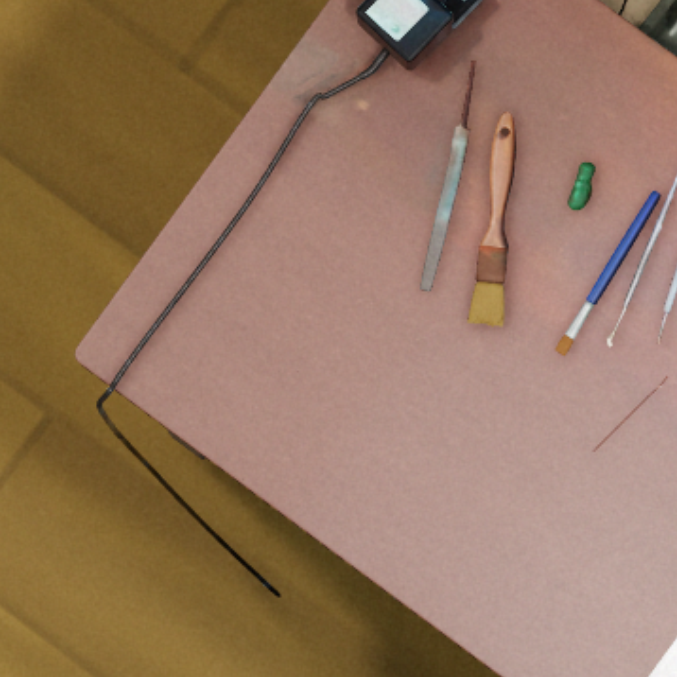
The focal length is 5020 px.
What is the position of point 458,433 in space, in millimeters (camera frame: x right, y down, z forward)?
(106, 84, 4419)

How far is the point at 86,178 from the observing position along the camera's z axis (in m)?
5.337

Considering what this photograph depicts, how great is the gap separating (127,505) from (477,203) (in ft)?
3.197

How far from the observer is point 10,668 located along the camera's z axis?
5.287 meters

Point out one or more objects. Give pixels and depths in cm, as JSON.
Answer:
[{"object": "wooden handled brush", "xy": [479, 311], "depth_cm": 442.1}]

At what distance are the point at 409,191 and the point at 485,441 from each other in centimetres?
23.1

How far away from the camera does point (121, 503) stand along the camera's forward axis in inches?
208.73

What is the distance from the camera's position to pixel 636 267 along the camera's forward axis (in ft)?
14.537

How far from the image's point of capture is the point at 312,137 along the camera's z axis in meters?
4.448

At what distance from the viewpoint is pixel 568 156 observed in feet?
14.574

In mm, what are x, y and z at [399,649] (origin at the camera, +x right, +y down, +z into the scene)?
(65, 327, 5280)

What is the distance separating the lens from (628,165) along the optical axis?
14.568ft

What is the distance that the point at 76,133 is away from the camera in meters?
5.342
